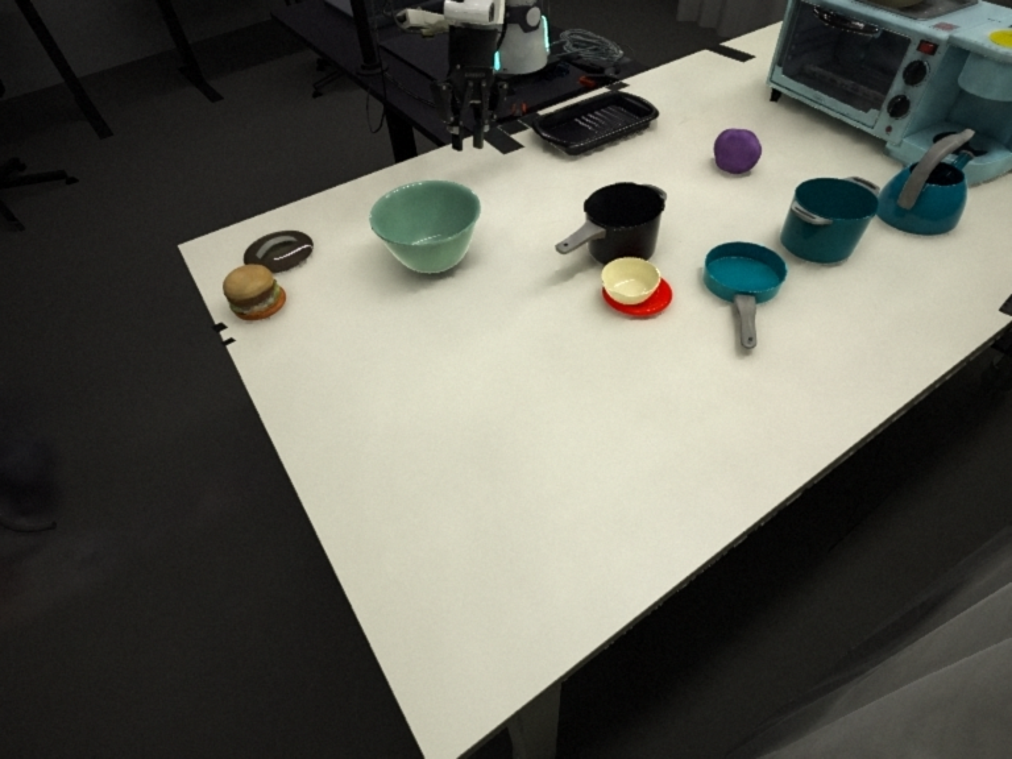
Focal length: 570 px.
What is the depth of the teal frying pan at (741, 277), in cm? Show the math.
Real size: about 9.6 cm
Edges: (702, 273), (765, 301)
Size in the image = sqrt((765 - 702)^2 + (301 - 273)^2) = 69 px
Distance from the camera = focal length * real size / size in the image = 570 * 9.6 / 69 = 79.3 cm
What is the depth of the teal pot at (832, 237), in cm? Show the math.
Real size: about 13.7 cm
Edges: (814, 262), (844, 177)
Size in the image = sqrt((844 - 814)^2 + (262 - 177)^2) = 90 px
Distance from the camera = focal length * real size / size in the image = 570 * 13.7 / 90 = 86.8 cm
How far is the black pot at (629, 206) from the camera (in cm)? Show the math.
Real size: about 13.1 cm
Edges: (602, 263), (619, 181)
Size in the image = sqrt((619 - 602)^2 + (263 - 181)^2) = 84 px
Distance from the camera = focal length * real size / size in the image = 570 * 13.1 / 84 = 88.9 cm
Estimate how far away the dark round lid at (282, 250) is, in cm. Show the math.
Real size: about 11.3 cm
Edges: (243, 258), (313, 245)
Size in the image = sqrt((313 - 243)^2 + (258 - 245)^2) = 71 px
Distance from the camera = focal length * real size / size in the image = 570 * 11.3 / 71 = 90.7 cm
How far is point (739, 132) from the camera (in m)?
0.983
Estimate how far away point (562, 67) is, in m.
1.381
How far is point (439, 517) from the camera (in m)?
0.622
